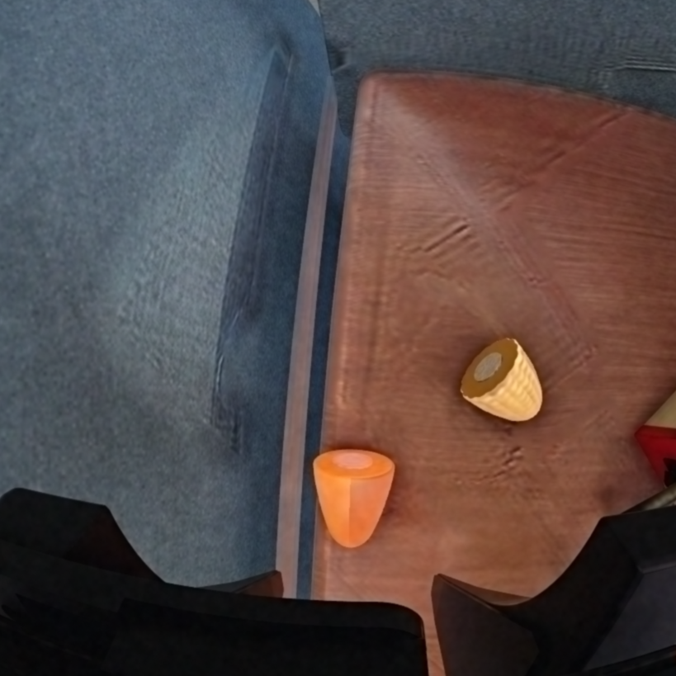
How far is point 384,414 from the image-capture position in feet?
0.68

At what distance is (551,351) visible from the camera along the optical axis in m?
0.20

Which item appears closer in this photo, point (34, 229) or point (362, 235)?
point (34, 229)

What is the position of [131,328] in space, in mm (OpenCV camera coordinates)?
(-98, -5, 191)

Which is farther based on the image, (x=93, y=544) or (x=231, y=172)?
(x=231, y=172)

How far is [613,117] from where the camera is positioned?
216 millimetres

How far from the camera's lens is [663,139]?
0.692 ft

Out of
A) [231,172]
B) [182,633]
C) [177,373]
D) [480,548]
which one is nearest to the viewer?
[182,633]

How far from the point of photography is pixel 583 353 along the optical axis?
201 mm

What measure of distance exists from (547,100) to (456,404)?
0.20m

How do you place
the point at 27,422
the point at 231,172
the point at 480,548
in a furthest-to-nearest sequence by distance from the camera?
1. the point at 231,172
2. the point at 480,548
3. the point at 27,422

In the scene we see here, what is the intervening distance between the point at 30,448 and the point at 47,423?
0.043ft

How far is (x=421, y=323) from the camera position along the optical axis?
0.21 metres

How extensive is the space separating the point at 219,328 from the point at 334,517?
0.421 ft

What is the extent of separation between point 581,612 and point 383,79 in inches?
10.75

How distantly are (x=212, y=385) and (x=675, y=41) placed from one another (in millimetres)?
350

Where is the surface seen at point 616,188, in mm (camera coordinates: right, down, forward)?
(164, -90, 210)

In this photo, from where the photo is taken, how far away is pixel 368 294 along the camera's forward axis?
21.7 cm

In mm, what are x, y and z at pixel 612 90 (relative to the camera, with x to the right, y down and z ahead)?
(186, -174, 224)

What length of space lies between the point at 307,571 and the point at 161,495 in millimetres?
214

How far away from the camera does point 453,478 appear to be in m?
0.20

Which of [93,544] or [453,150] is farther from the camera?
[453,150]

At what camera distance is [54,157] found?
14.8cm
